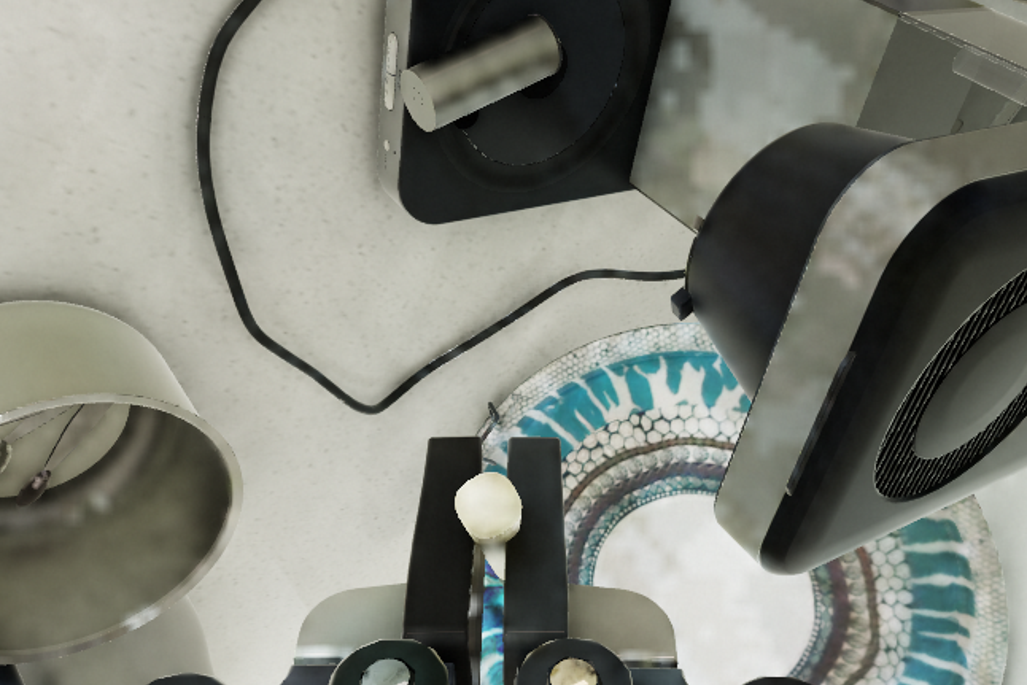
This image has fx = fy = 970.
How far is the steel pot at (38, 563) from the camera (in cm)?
52.1
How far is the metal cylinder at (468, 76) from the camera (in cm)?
50.5
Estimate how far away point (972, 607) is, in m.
0.683
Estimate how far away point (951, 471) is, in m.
0.414
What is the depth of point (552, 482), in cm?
12.3
